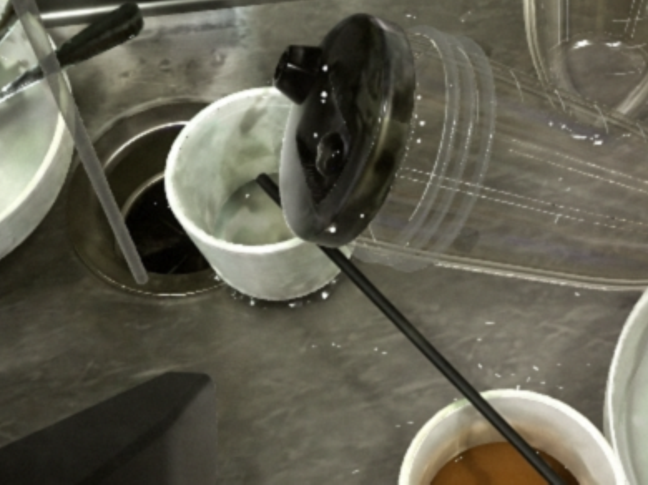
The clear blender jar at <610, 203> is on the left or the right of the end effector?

Right.

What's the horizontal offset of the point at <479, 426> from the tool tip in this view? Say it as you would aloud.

Left by seventeen millimetres.

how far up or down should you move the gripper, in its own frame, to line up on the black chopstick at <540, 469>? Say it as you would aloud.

Down by one hundred ninety-two millimetres.

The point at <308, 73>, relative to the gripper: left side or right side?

Left.

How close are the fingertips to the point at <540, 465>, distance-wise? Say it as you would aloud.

Three hundred seventy-nine millimetres.

